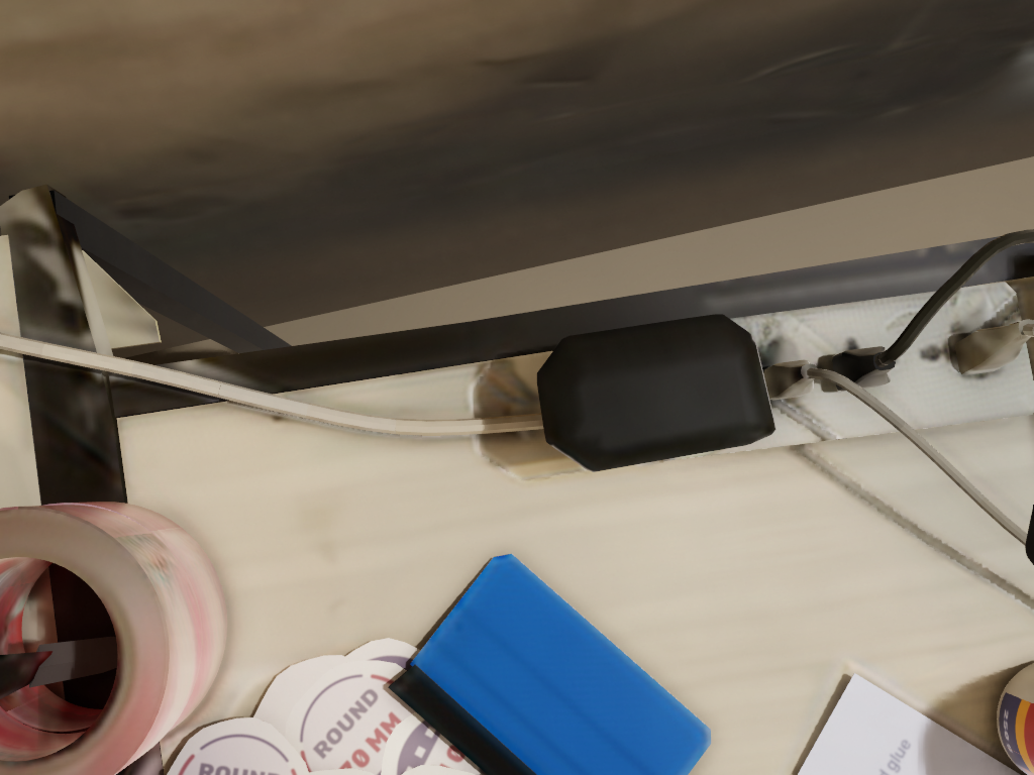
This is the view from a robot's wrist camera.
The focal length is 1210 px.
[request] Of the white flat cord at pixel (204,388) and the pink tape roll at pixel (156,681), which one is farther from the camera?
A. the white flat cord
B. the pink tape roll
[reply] A
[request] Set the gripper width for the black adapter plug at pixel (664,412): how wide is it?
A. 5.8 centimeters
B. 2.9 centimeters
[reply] A
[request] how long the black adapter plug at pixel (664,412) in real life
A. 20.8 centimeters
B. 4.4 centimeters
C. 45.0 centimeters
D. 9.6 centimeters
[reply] D
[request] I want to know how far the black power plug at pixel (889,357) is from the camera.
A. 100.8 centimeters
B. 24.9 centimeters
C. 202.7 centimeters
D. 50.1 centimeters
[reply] D
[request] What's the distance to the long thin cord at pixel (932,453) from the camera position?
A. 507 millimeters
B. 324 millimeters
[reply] A
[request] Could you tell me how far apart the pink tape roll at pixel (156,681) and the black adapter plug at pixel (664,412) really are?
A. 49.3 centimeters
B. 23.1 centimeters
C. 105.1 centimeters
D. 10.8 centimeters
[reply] B
